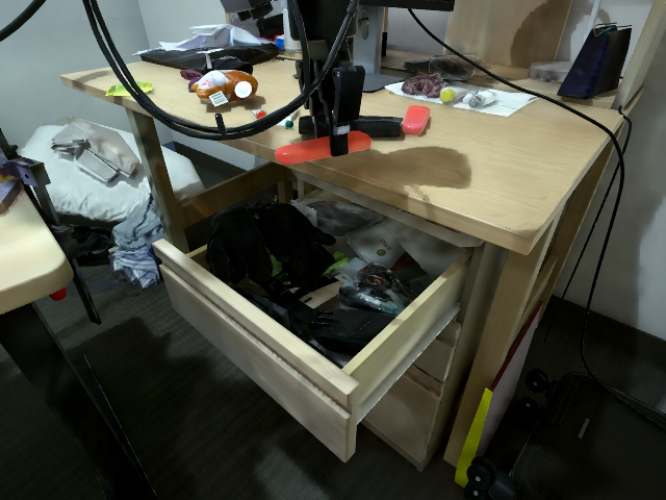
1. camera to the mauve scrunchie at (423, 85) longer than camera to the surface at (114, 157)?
no
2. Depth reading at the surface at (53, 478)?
94.7 centimeters
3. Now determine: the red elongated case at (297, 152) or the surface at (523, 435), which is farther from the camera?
the surface at (523, 435)
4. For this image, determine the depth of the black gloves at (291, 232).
64.3 centimeters
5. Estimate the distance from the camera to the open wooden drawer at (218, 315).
52.6 centimeters
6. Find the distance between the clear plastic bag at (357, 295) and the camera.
59.0 centimeters
